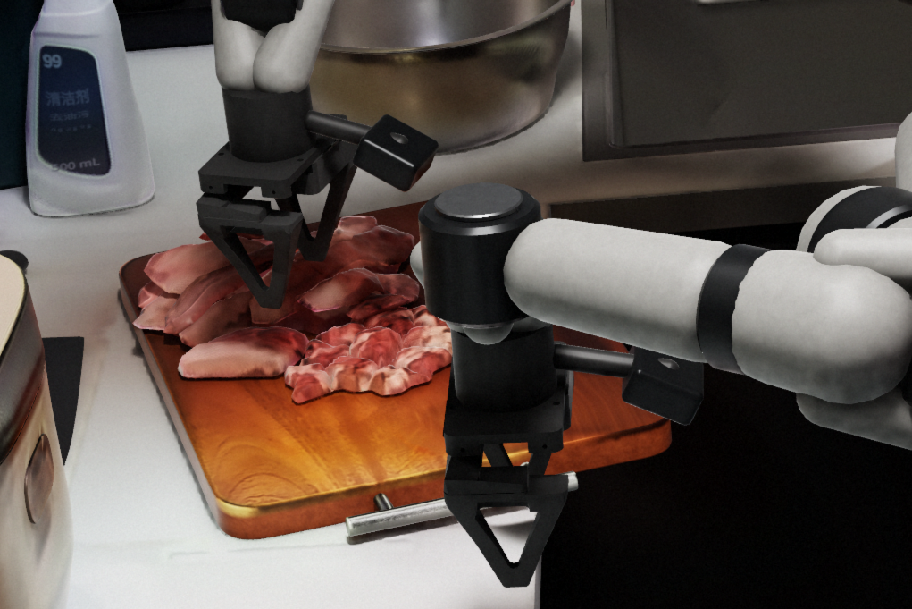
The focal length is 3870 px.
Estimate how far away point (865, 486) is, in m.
2.971
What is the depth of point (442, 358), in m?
2.567
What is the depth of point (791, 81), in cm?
328.4
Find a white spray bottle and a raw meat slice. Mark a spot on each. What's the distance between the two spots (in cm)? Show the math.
White spray bottle: at (68, 57), depth ≈ 283.8 cm
Raw meat slice: at (215, 356), depth ≈ 258.3 cm
Difference in the image plane ≈ 25.4 cm
Depth difference = 283.8 - 258.3 = 25.5 cm
Straight-line distance = sqrt(difference in the image plane^2 + depth difference^2) = sqrt(25.4^2 + 25.5^2) = 36.0 cm
